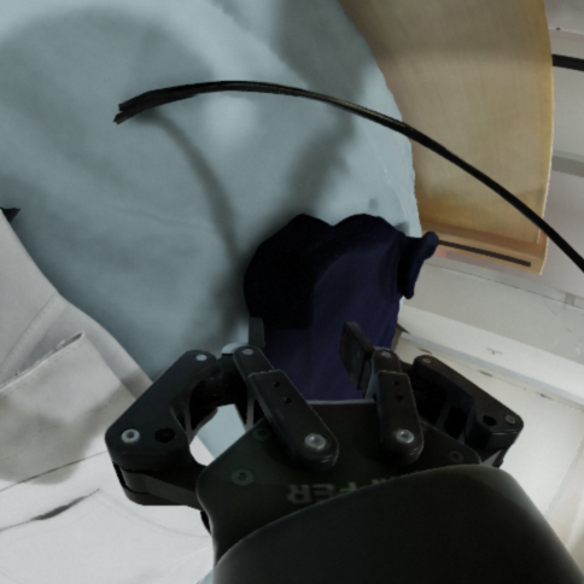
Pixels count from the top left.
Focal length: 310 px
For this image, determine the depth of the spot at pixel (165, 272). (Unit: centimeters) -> 15.1cm
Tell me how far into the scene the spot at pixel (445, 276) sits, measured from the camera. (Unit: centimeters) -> 145.8cm
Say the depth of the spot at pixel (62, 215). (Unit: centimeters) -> 9.9cm
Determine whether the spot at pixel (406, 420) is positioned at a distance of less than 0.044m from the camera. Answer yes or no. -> no
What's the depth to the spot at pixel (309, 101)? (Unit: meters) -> 0.177m
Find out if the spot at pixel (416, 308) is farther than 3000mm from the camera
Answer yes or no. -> no
